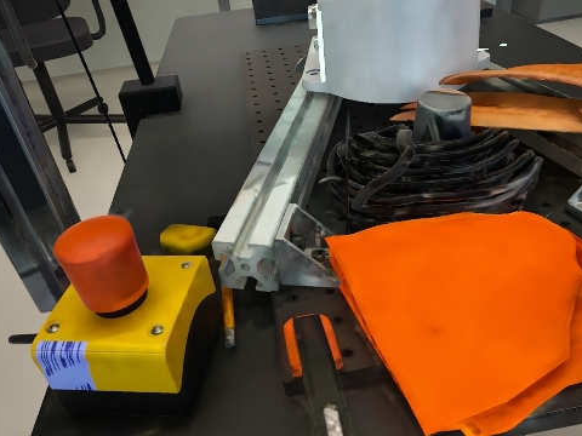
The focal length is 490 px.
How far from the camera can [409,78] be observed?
0.421 m

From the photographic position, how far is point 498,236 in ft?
1.007

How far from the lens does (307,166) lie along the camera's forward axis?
0.393 m

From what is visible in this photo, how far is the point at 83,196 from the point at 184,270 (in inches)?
68.91

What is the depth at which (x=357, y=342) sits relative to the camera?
0.283 metres

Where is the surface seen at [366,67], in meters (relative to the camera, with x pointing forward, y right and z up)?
(0.429, 0.067, 0.132)

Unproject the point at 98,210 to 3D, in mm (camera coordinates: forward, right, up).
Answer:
(1787, -690, 28)

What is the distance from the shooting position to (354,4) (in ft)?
1.349

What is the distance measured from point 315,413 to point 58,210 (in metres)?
0.213

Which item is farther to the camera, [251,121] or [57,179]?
[251,121]

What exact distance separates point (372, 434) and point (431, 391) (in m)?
0.037

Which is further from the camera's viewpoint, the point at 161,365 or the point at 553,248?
the point at 553,248

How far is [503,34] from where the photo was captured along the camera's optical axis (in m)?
0.742

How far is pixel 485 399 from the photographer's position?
0.243 metres

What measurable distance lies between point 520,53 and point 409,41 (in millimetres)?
346

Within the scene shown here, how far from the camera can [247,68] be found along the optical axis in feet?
2.275
